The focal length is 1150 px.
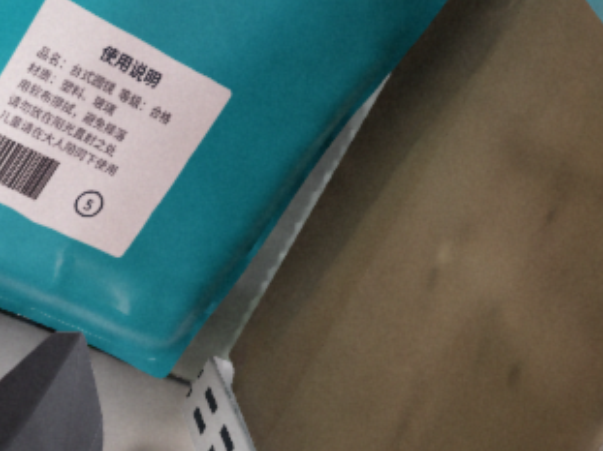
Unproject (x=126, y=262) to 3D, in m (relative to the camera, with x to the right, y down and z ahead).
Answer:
(-0.065, 0.014, 0.437)

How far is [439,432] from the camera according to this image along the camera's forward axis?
0.343m

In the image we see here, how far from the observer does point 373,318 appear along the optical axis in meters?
0.410

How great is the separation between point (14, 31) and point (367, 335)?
0.159 m

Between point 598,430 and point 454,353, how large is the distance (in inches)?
3.02

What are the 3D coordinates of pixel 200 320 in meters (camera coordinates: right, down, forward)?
(-0.041, 0.038, 0.473)

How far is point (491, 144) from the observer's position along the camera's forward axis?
0.387m

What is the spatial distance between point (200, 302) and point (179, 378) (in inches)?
3.08

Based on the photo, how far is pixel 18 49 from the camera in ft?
1.270

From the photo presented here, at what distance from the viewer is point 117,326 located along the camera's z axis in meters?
0.457

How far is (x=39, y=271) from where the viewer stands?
1.423 ft

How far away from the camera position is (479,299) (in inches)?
13.93

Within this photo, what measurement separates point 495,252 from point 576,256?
41 millimetres

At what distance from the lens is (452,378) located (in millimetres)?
349

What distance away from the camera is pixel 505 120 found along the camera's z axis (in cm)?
38.6

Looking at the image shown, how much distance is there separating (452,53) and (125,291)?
6.14 inches

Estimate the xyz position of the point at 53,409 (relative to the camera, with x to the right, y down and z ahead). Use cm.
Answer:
(-2.1, 1.6, 9.9)

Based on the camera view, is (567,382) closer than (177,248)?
Yes

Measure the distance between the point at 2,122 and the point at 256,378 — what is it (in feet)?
0.496
